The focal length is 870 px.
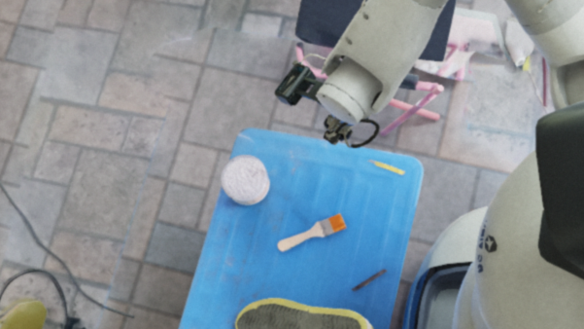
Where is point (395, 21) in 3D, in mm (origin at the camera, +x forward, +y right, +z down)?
(1151, 137, -189)

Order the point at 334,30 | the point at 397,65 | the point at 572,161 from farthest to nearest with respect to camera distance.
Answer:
the point at 334,30, the point at 397,65, the point at 572,161

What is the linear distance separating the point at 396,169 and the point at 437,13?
0.608 m

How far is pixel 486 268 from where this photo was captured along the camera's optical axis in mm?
1072

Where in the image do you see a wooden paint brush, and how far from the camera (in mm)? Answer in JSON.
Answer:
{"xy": [336, 226], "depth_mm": 1692}

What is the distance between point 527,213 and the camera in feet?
3.389

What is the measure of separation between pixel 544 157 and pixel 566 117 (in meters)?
0.041

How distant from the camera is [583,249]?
73.8cm

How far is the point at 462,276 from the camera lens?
1.869 metres

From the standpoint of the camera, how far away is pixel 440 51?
2033mm

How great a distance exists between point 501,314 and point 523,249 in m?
0.084

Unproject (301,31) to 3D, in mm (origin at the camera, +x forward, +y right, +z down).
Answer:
(2081, 23, -319)

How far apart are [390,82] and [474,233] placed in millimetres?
719

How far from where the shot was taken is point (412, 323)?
6.195ft

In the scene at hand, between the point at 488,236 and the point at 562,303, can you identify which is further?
the point at 488,236

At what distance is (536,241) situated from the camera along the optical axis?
100.7 cm

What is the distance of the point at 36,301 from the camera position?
86.74 inches

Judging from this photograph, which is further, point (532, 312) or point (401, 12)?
point (401, 12)
